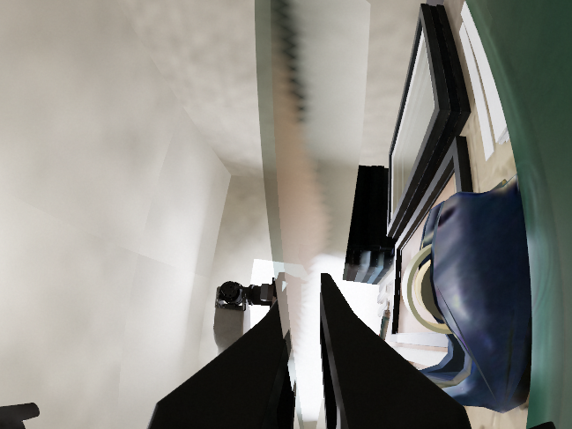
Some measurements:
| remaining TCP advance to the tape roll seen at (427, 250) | 122 mm |
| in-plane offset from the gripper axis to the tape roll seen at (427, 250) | right: 94 mm, down: 79 mm |
